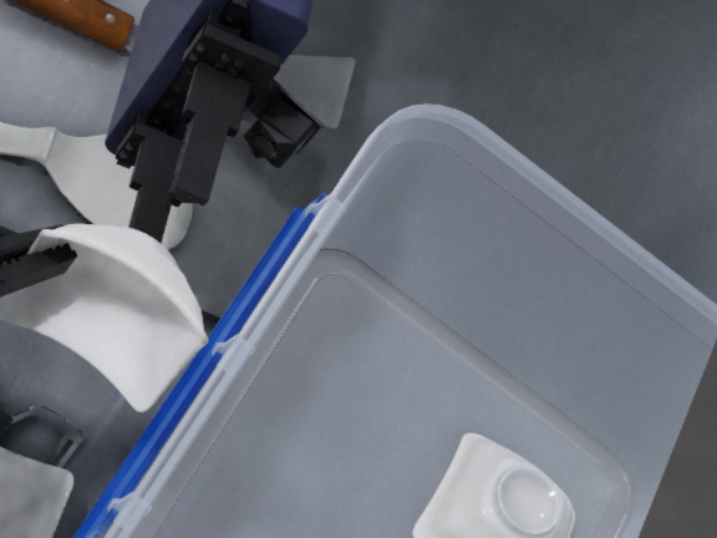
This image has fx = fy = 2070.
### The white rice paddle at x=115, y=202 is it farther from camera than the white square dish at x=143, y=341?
yes

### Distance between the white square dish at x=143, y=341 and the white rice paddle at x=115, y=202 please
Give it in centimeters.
26.0 centimetres

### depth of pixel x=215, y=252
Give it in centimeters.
118.3 centimetres

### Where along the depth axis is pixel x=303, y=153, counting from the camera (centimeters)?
124.1 centimetres

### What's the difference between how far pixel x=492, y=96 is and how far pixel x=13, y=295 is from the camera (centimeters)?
43.4 centimetres

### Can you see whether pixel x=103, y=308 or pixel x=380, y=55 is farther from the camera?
pixel x=380, y=55

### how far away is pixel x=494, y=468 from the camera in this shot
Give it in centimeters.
115.6 centimetres

